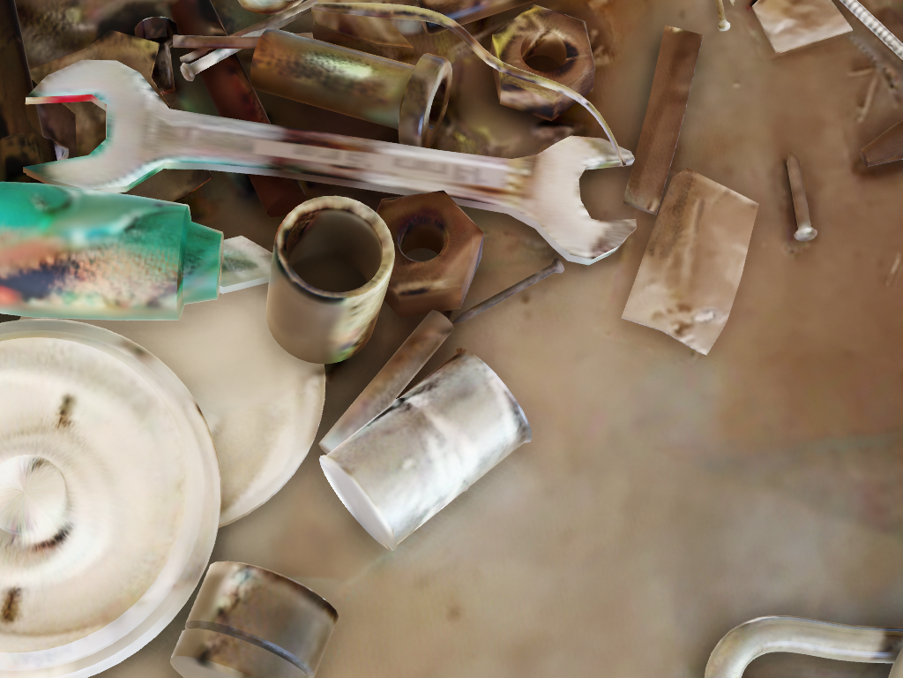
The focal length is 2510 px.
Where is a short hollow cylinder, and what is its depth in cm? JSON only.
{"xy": [333, 287], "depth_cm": 62.2}
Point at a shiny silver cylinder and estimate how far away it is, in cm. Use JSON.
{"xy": [450, 449], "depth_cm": 59.5}
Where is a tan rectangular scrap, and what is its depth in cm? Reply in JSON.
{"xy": [684, 260], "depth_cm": 64.2}
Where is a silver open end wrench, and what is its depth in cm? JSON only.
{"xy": [250, 149], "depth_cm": 63.3}
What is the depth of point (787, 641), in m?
0.590
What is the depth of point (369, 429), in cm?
59.9
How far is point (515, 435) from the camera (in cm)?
60.4
